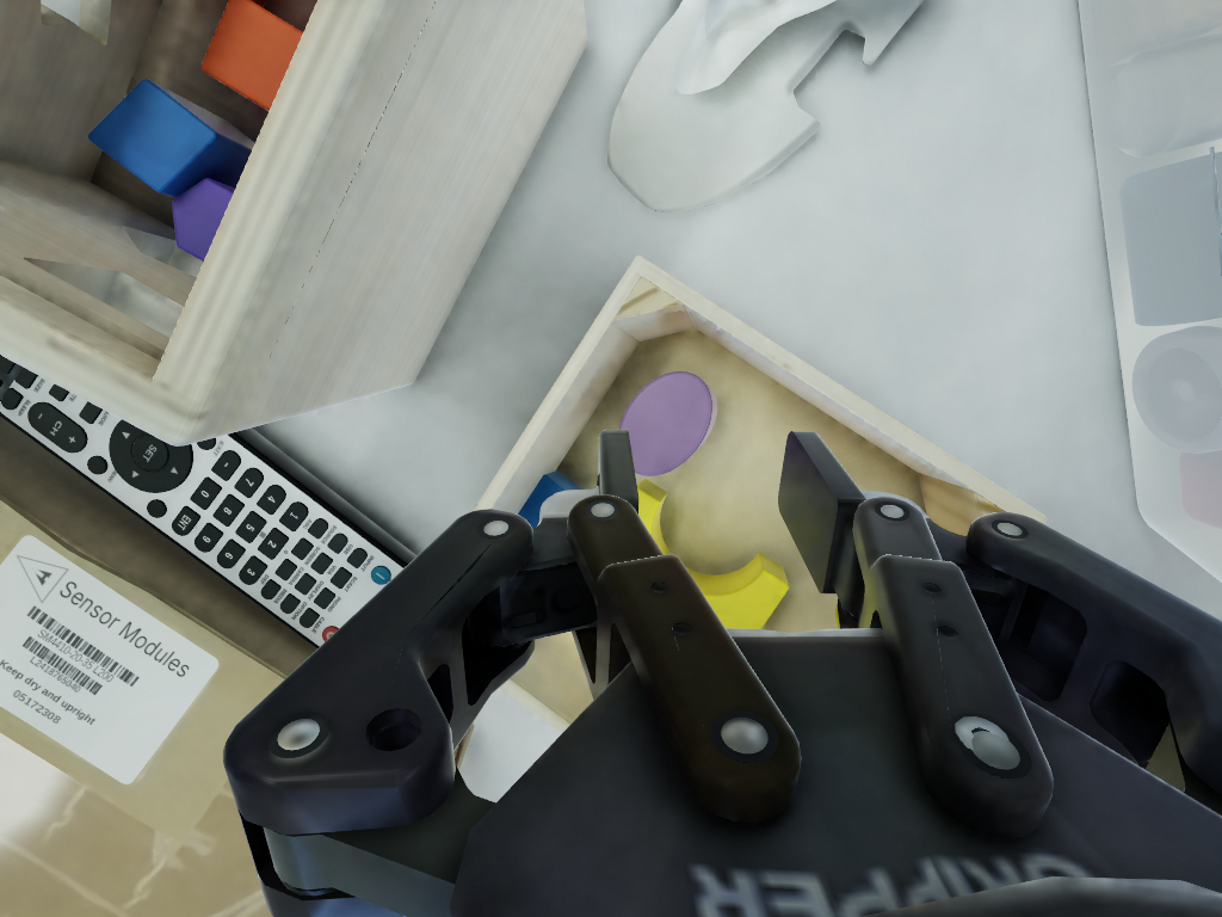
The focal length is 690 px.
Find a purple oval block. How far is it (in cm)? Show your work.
Pixel: (684, 404)
Endpoints: (637, 394), (695, 452)
Apparent size = √((695 − 637)² + (452 − 394)²) = 82 px
True size ≈ 2.4 cm
Distance from the camera = focal length × true size ÷ apparent size = 690 × 2.4 ÷ 82 = 20.2 cm
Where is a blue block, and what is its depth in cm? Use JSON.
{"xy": [178, 131], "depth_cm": 20.1}
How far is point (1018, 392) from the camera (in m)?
0.262
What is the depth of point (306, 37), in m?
0.111
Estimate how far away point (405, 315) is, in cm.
20.8
